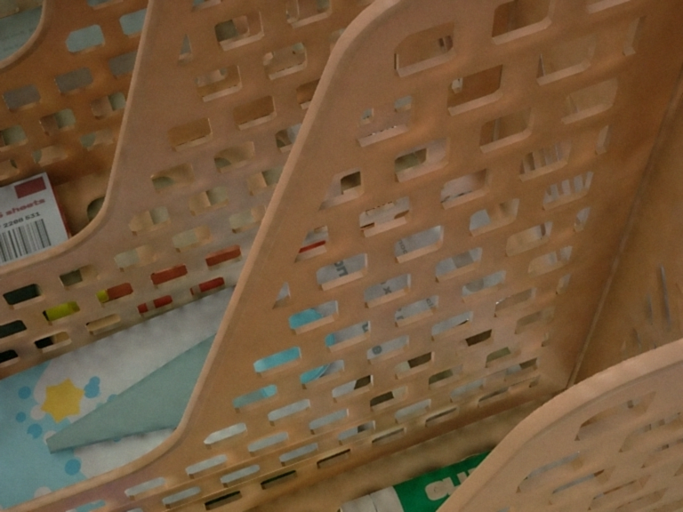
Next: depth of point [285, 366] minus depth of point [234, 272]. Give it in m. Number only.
-0.116
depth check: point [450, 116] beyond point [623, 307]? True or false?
False.
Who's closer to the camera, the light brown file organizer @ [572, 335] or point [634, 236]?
point [634, 236]
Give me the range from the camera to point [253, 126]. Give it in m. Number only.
0.387
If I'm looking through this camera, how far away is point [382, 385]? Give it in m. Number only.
0.391
